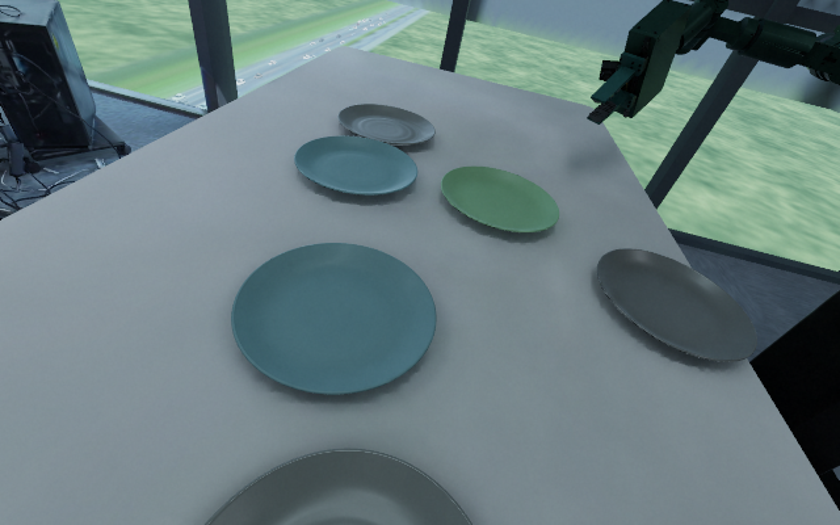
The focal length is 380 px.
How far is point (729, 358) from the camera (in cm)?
39.3
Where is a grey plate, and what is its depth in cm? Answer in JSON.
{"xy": [677, 298], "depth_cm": 47.7}
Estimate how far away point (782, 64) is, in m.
0.690
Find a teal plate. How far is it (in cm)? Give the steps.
Position in the image: (319, 343)
Endpoints: (231, 318), (437, 318)
Size in the image = 437 − 231 = 206 px
Real size ≈ 18.1 cm
Distance from the camera = focal length × real size / size in the image = 380 × 18.1 / 206 = 33.4 cm
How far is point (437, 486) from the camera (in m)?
0.249
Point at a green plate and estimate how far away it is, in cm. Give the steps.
Position in the image: (483, 189)
Endpoints: (441, 179), (558, 219)
Size in the image = √((558 − 441)² + (219 − 179)²) = 124 px
Real size ≈ 18.3 cm
Distance from the camera = focal length × real size / size in the image = 380 × 18.3 / 124 = 56.1 cm
